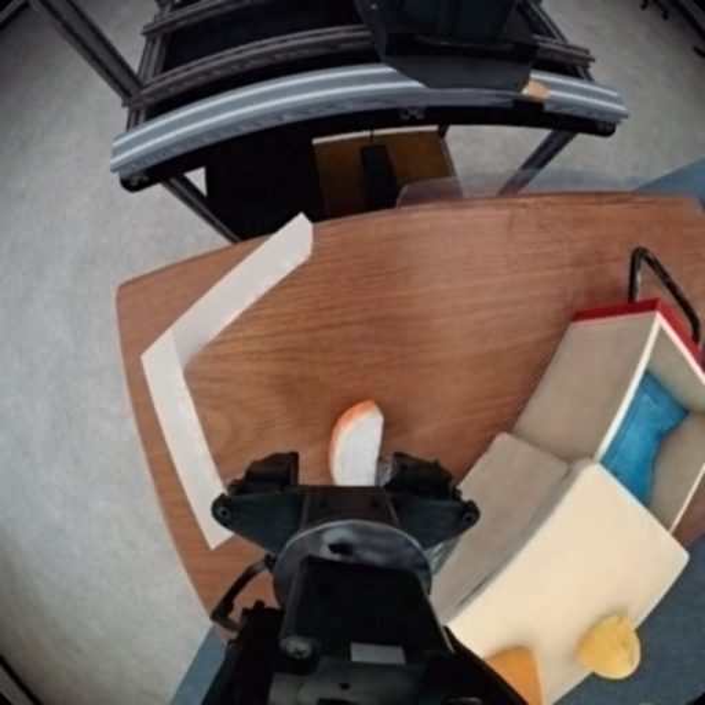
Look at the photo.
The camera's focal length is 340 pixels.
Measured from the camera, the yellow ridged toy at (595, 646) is 9.3 centimetres away.
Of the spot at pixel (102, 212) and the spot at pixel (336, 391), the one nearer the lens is the spot at pixel (336, 391).
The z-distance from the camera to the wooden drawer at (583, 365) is 16.6 centimetres.
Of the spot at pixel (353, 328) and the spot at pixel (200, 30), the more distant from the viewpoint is the spot at pixel (200, 30).
